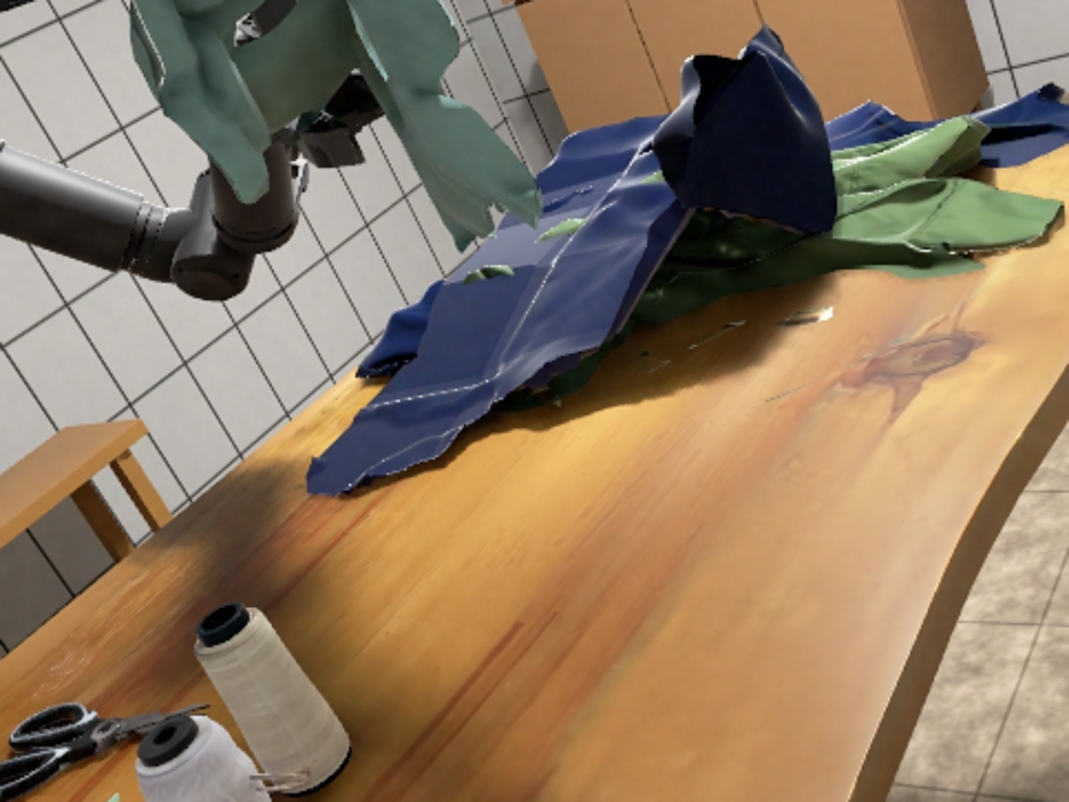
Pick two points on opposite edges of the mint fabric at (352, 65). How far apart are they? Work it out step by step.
Physical span ≈ 13.9 cm
Endpoints: (209, 156), (445, 7)
Span in pixels = √((445 − 209)² + (156 − 7)²) = 279 px
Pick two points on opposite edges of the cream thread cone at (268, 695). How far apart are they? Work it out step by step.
Physical span ≈ 13.3 cm
Endpoints: (212, 611), (327, 784)
Span in pixels = √((327 − 212)² + (784 − 611)²) = 208 px
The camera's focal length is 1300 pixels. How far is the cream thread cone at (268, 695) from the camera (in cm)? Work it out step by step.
Distance from the camera = focal length × physical span / span in pixels = 1300 × 13.3 / 208 = 83.1 cm
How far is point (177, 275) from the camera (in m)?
1.29
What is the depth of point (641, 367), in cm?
120.5
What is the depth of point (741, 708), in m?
0.73
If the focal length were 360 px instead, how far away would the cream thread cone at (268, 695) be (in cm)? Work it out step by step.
Distance from the camera = focal length × physical span / span in pixels = 360 × 13.3 / 208 = 23.0 cm
